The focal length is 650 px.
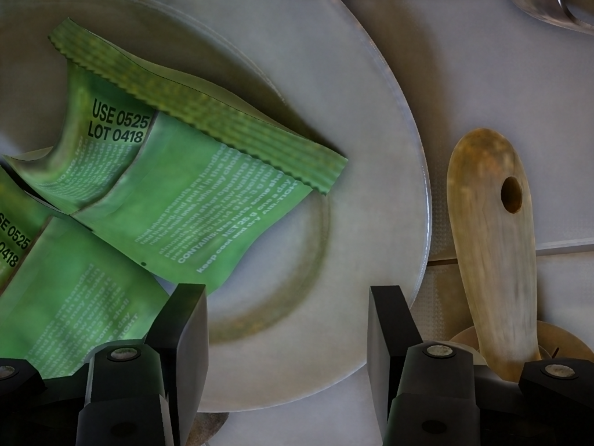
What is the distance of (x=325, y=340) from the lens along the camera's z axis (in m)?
0.24

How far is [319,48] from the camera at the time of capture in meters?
0.17

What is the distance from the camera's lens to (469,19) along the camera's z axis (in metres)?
0.18

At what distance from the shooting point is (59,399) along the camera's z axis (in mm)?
104

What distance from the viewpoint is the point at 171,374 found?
11.9 cm

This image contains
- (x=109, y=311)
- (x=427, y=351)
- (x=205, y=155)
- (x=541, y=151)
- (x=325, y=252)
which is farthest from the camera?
(x=109, y=311)

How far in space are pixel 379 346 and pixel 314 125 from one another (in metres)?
0.08

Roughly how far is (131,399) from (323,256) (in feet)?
0.46

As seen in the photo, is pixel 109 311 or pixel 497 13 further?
pixel 109 311

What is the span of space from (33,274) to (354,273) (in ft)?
0.39

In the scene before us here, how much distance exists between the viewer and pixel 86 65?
0.16 metres

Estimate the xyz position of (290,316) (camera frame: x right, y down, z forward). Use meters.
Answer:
(-0.003, 0.035, 0.245)

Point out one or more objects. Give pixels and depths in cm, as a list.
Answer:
- green packet [165, 202]: 19.7 cm

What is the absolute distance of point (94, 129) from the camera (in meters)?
0.17

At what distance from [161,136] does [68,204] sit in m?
0.06

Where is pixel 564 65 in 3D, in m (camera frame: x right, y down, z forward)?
(0.077, -0.045, 0.186)

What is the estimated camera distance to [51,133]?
226 millimetres

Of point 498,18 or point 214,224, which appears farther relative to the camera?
point 214,224
